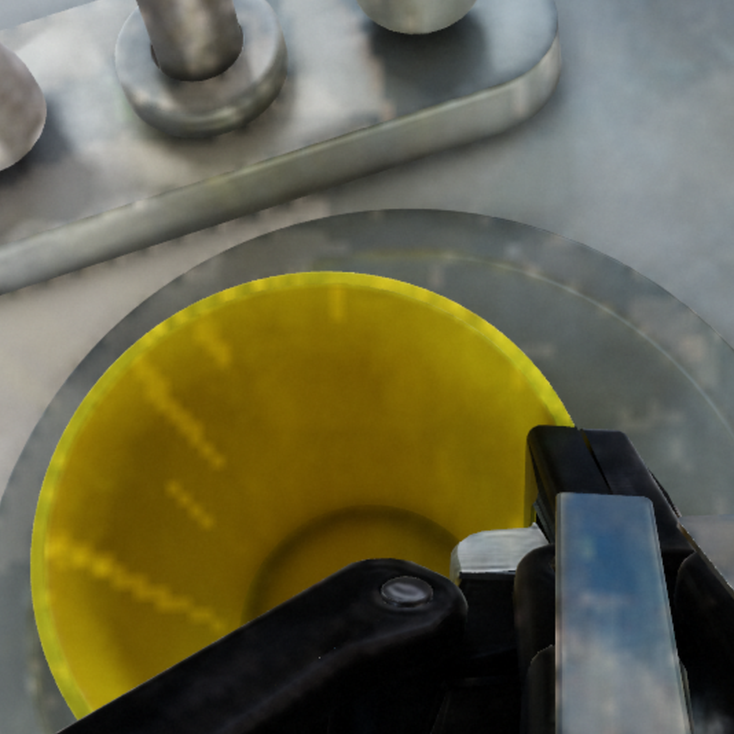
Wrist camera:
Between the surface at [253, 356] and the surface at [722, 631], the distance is 0.097 metres.
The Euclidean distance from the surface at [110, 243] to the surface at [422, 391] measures 0.096 metres.
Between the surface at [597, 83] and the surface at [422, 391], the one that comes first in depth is the surface at [422, 391].
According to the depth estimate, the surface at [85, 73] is 0.267 metres from the camera.
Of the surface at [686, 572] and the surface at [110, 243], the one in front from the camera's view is the surface at [686, 572].
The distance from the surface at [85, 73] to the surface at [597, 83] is 0.116 metres.
